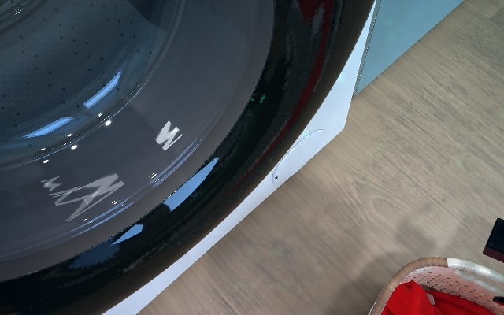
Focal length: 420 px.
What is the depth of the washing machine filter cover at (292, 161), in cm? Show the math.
Physical size ≈ 10.8 cm
Endpoints: (273, 181), (323, 131)
Apparent size = √((323 - 273)² + (181 - 131)²) = 71 px
Distance = focal length × physical size / apparent size = 420 × 10.8 / 71 = 63.9 cm
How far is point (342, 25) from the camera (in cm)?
32.9
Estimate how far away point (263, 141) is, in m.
0.408
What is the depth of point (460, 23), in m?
0.798
